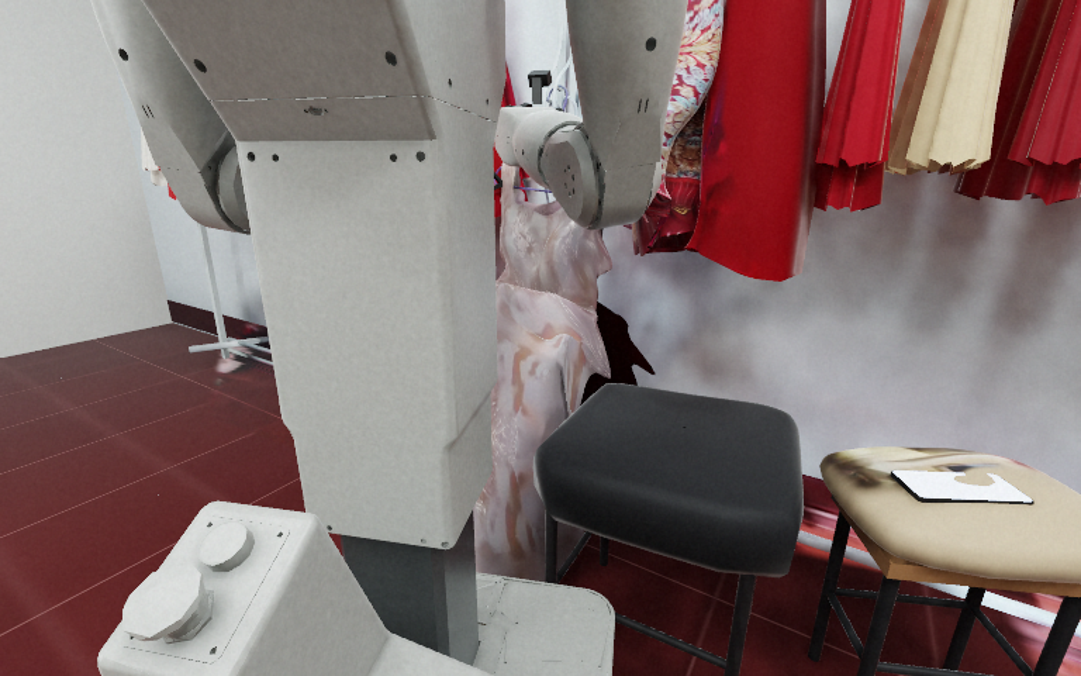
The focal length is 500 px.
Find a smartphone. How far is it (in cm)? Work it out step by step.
Location: (929, 492)
Opposite edges: (902, 486), (1017, 489)
Size in the image = sqrt((1017 - 902)^2 + (489 - 486)^2) = 115 px
Physical size ≈ 16.5 cm
Depth = focal length * physical size / size in the image = 500 * 16.5 / 115 = 71.7 cm
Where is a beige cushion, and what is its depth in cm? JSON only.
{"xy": [1023, 549], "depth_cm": 65.4}
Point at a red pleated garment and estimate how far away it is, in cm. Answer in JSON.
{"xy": [867, 68], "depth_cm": 72.4}
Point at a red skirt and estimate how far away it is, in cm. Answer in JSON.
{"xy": [743, 199], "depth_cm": 82.3}
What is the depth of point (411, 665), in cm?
45.2
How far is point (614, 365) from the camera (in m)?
1.311
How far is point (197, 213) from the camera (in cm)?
59.3
